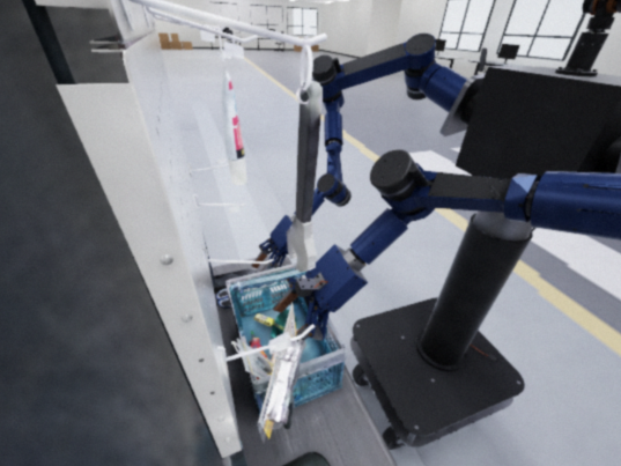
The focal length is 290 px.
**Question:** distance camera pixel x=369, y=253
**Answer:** About 46.5 cm.

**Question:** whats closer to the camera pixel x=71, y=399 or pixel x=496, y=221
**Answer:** Pixel x=71, y=399 is nearer the lens.

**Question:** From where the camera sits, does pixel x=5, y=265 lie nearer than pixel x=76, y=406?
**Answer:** Yes

